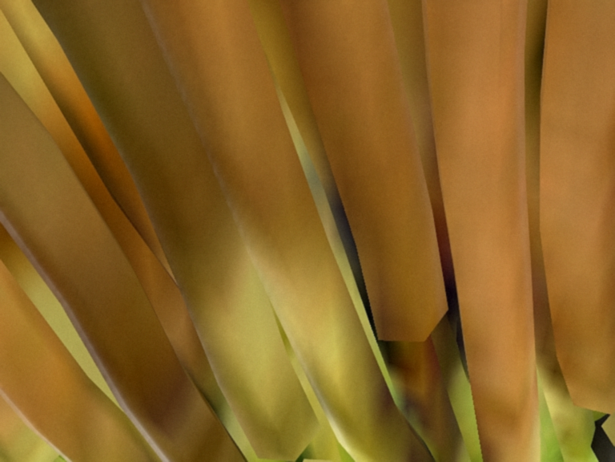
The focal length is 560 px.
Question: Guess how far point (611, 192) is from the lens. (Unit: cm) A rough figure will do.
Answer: I'd say 3 centimeters.

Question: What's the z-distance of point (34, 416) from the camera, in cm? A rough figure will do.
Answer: Close to 3 centimeters.

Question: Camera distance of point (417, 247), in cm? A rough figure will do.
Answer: 3 centimeters or so.

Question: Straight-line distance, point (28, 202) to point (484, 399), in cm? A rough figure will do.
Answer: It's about 3 centimeters.

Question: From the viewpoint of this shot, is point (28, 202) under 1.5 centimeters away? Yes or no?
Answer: No

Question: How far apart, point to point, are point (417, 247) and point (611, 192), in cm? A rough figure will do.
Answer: It comes to 1 centimeter.

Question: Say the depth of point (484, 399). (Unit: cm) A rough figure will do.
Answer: Point (484, 399) sits about 4 centimeters away.

